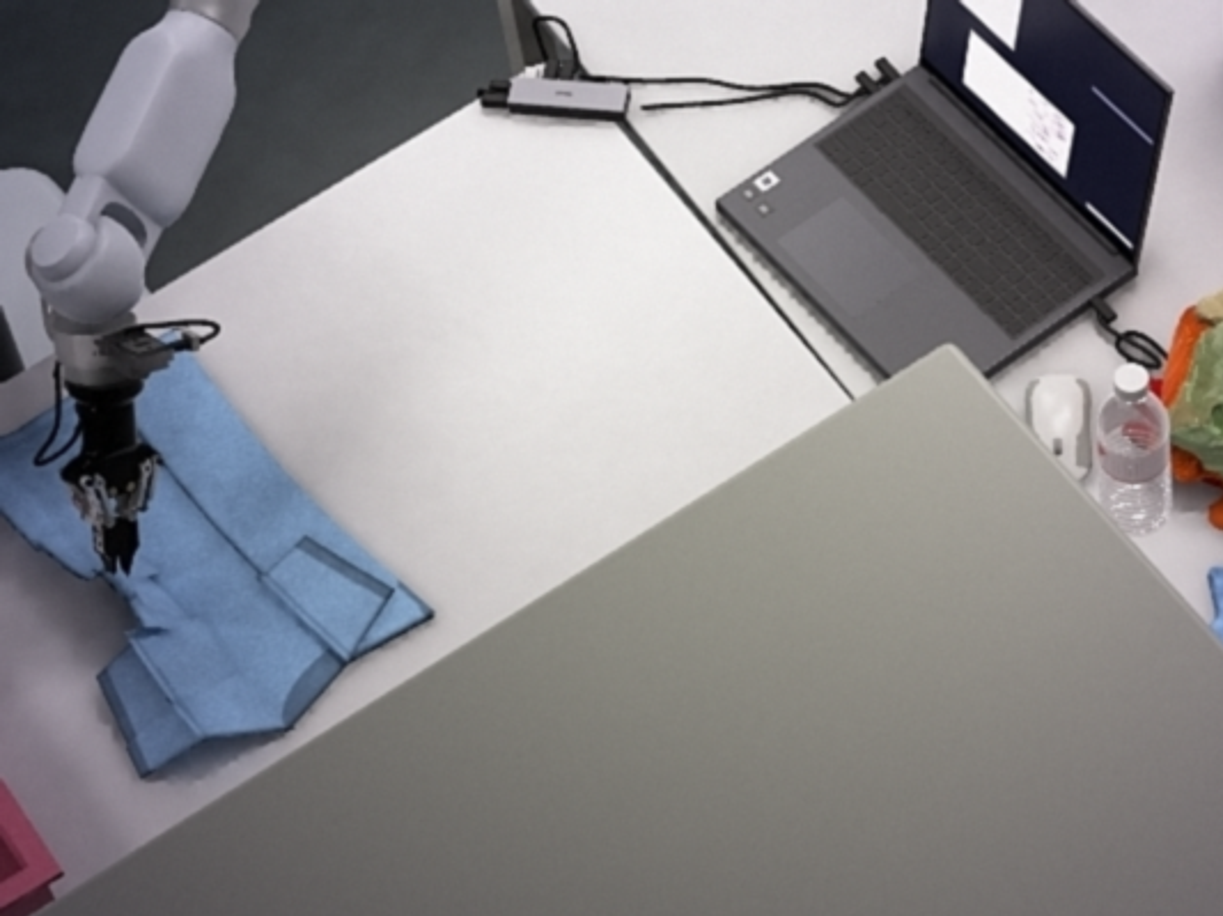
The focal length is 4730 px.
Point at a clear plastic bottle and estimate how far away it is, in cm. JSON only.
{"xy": [1120, 490], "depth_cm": 422.9}
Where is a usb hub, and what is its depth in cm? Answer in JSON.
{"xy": [558, 95], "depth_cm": 461.0}
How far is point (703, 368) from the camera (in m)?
4.439
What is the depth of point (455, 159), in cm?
460.3
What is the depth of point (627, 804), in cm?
292.0
